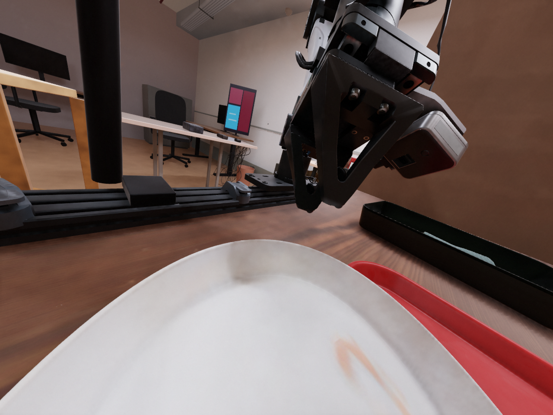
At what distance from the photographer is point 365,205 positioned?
346 millimetres

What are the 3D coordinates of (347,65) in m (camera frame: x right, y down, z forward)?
(0.039, -0.079, 0.092)

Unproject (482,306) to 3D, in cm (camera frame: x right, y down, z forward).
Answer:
(25.0, 12.0, 20.2)

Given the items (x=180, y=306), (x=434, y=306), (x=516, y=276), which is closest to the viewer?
(x=180, y=306)

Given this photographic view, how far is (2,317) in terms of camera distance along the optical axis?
85mm

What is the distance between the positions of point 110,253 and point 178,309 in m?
0.102

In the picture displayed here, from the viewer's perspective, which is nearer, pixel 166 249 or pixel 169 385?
pixel 169 385

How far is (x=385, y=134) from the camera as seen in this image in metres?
0.103

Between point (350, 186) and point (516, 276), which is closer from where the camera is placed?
point (350, 186)

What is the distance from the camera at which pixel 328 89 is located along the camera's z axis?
93 mm

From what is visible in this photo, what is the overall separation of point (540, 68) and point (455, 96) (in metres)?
0.154

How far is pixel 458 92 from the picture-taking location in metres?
0.541

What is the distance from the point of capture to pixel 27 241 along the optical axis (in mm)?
124

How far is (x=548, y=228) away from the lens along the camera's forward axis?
46.1 cm

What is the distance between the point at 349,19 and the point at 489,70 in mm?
788

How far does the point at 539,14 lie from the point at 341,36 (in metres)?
0.835

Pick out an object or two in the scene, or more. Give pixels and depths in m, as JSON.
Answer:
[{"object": "tray", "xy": [510, 279], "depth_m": 0.204}]

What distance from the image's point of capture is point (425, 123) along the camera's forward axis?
0.403ft
